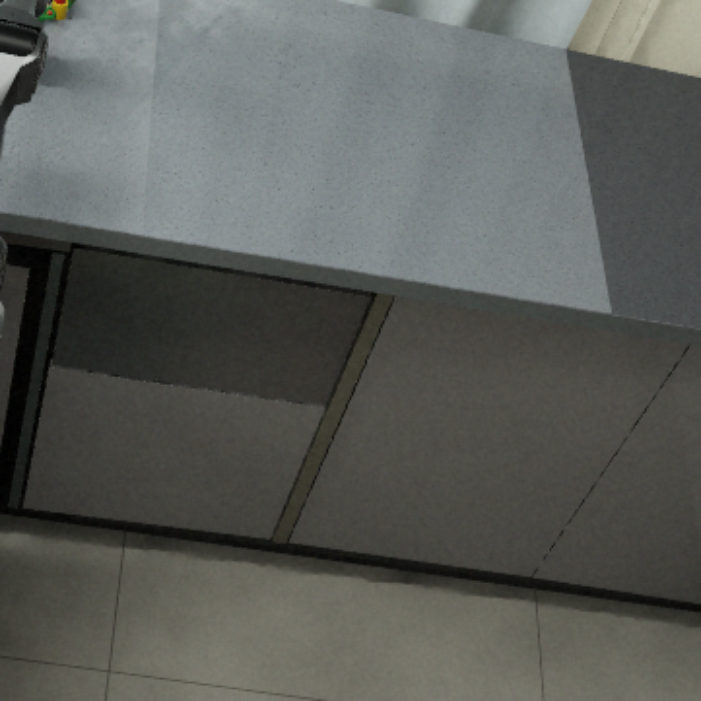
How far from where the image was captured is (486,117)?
8.276 ft

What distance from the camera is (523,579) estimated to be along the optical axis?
289.9cm

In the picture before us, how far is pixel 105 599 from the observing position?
2.736 metres

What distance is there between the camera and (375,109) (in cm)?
246.0

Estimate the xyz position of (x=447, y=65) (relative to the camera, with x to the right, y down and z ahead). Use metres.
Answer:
(0.160, -0.469, 2.582)

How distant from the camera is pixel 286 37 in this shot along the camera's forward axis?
8.246 feet

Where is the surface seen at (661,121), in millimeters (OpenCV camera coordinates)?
(525, -386, 2643)

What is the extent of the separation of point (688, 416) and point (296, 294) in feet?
2.280

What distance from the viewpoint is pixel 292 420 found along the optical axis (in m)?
2.522

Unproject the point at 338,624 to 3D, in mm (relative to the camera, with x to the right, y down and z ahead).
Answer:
(-21, 502, 2831)

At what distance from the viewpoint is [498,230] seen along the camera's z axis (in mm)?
2358

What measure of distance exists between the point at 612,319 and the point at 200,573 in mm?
949

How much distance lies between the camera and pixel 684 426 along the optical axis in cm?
253.8

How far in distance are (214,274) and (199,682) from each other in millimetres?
810

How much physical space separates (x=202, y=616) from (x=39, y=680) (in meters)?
0.317

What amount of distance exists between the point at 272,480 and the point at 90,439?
0.320 metres

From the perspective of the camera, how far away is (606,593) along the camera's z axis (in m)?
2.939
